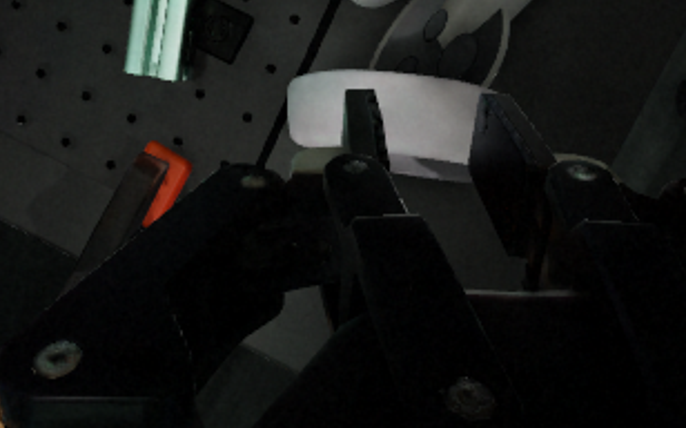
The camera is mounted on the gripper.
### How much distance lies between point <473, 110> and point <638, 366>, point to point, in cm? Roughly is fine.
18

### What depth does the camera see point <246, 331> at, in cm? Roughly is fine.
12

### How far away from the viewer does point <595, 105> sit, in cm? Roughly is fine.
33

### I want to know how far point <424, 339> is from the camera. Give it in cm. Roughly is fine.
8

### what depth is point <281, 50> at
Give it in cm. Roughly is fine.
32

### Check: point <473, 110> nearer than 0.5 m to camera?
yes

